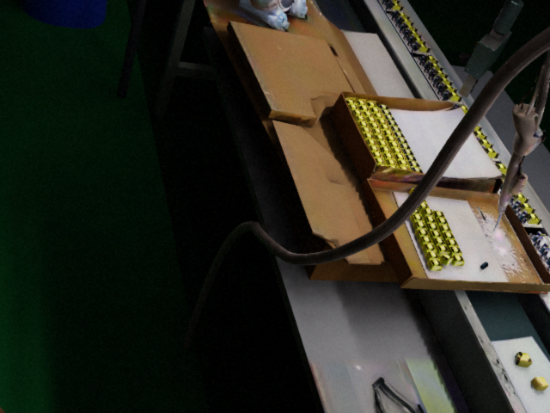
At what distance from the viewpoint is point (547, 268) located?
176.5cm

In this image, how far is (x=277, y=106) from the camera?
1.86 m

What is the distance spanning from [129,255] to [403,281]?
1174mm

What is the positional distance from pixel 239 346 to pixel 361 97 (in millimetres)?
862

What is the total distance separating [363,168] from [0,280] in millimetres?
1137

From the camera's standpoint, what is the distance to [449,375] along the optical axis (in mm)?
1617

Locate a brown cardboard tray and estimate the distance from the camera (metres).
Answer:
[511, 261], 1.733 metres

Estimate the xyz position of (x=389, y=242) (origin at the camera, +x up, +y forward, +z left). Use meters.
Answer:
(-0.072, 1.637, -0.233)

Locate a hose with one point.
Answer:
(493,83)

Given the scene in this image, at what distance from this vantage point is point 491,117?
3.26 meters

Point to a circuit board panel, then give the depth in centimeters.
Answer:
[444, 91], 221.8 centimeters

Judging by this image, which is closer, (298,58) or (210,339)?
(298,58)

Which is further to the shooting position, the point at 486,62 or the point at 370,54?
the point at 370,54

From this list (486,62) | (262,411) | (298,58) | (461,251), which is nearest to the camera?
(461,251)

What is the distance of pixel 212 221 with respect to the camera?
274.4 centimetres

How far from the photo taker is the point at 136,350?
225.5cm

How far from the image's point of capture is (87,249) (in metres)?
2.48

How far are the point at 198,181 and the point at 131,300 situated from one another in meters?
0.63

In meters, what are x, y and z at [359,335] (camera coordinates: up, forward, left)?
(-0.260, 1.622, -0.170)

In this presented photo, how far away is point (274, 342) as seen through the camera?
7.967 feet
